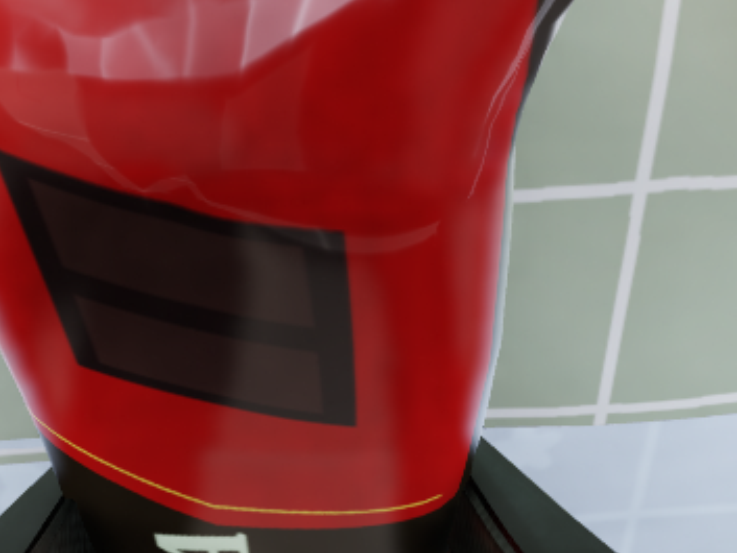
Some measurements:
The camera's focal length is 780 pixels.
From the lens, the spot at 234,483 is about 7 cm away.
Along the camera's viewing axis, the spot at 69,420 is 7 cm out.
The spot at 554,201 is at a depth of 13 cm.
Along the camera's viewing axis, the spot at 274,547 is 8 cm out.
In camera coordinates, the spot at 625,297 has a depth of 14 cm.
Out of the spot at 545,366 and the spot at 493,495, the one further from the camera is the spot at 545,366.
